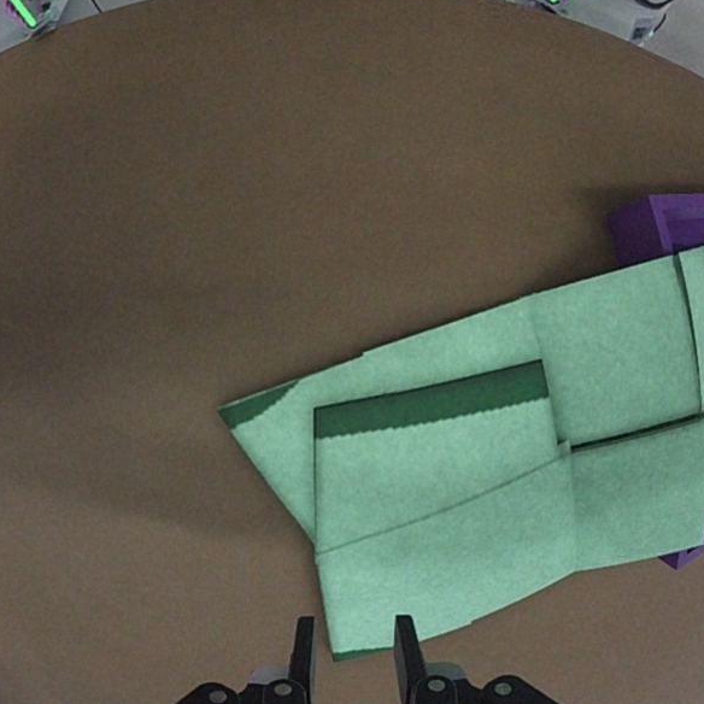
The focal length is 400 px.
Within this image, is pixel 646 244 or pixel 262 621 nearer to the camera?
pixel 646 244

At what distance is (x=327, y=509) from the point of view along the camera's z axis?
17.5cm

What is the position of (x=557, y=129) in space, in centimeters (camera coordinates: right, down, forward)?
(12.2, -13.0, 19.0)

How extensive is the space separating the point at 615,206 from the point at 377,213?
0.145m

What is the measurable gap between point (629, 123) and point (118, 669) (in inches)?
20.22

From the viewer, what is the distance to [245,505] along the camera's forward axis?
187 millimetres

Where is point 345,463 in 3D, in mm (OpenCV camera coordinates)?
(-3, 50, 175)

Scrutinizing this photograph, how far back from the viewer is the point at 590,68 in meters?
0.190

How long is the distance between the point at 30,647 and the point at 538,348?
421 mm

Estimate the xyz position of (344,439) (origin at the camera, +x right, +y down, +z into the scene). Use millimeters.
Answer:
(-3, 39, 175)

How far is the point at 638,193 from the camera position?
0.632ft

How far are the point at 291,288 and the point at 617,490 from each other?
19.6 cm

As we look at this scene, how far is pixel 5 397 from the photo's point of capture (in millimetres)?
180

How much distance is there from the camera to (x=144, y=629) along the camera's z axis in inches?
7.33

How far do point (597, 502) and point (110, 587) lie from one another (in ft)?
0.935

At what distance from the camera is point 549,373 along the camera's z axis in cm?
18.2

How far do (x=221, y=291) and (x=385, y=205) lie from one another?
90 mm

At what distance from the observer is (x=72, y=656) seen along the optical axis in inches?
7.26

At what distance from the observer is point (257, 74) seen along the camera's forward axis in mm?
182
